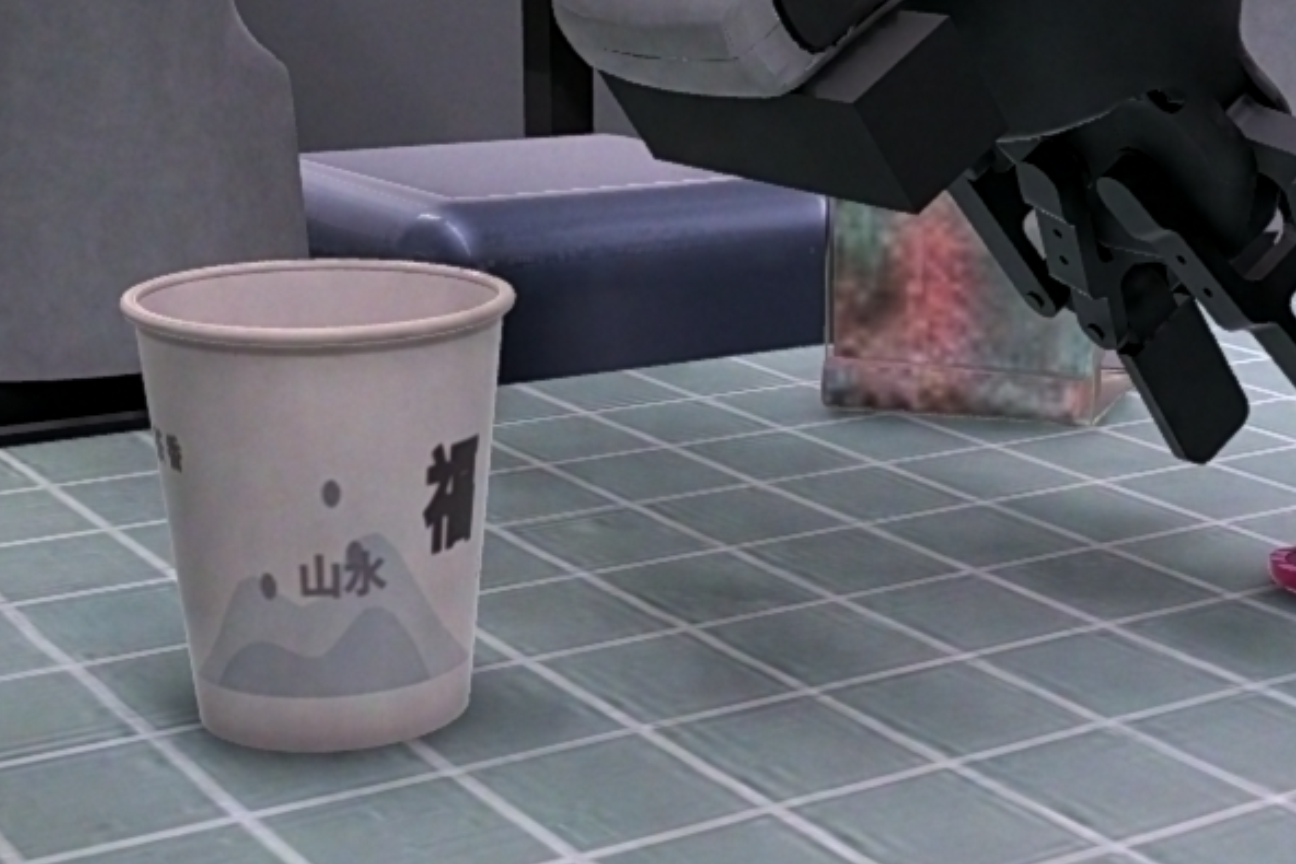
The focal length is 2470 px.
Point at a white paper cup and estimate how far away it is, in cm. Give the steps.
Location: (270, 530)
Endpoints: (164, 506), (485, 506)
Size in the image = 485 - 164 = 321 px
True size ≈ 5.8 cm
Distance = focal length × true size / size in the image = 2470 × 5.8 / 321 = 44.6 cm
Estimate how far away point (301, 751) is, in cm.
45.9
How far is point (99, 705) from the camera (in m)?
0.48
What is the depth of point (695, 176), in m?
1.02
